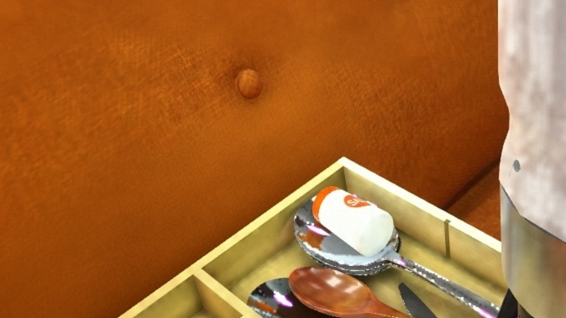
The white shaker measures 3.1 cm across.
The longest side of the white shaker is approximately 6.1 cm.
